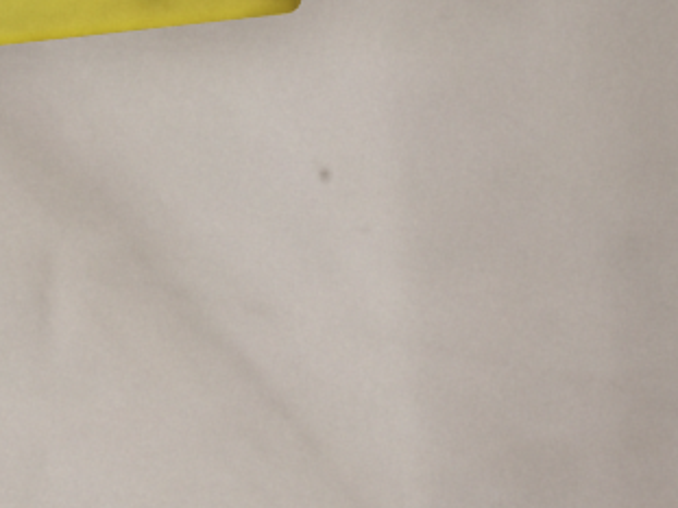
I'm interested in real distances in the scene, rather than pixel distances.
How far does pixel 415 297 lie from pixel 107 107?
0.102ft

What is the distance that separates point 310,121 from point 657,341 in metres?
0.04

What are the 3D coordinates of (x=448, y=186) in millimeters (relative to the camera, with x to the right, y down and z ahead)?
(9, -6, 152)

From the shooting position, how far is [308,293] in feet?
0.52

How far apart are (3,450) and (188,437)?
0.057 ft

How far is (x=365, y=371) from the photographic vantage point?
162mm

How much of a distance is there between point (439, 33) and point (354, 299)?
0.03 metres

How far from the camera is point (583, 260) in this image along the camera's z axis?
6.08 inches

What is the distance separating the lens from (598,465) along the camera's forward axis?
165 mm

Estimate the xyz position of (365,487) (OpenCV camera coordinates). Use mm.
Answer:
(2, 22, 168)

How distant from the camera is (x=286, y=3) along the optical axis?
113 mm

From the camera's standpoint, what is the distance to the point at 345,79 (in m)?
0.15

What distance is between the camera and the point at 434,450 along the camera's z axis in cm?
16.5

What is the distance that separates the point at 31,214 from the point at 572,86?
0.05 metres

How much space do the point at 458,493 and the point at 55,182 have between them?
0.156 feet

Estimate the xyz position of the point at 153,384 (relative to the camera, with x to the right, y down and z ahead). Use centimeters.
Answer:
(-1.7, 1.2, 16.4)

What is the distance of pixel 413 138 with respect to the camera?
15.0cm

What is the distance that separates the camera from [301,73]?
0.483 feet
